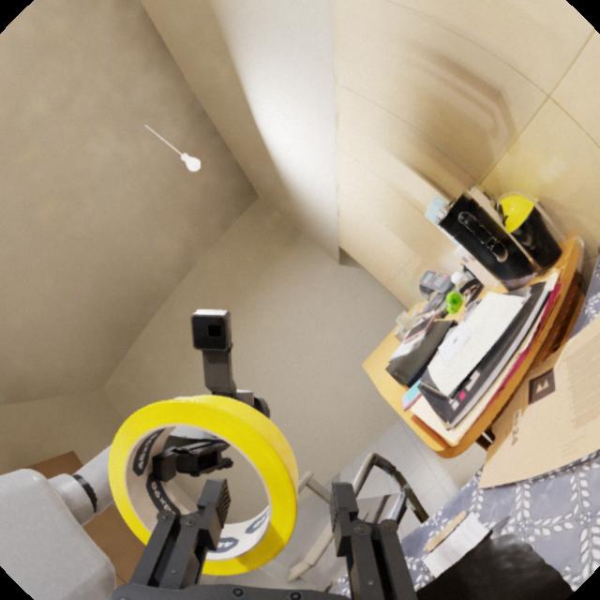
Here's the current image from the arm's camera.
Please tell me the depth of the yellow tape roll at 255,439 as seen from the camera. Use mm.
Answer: 116 mm
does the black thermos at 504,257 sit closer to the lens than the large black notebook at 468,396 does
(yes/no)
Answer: no
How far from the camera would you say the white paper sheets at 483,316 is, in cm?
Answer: 44.8 cm
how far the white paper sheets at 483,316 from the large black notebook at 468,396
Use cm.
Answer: 17.5 cm
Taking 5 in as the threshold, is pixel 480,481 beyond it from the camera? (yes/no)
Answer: yes
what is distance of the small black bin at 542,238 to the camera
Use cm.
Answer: 37.8 cm
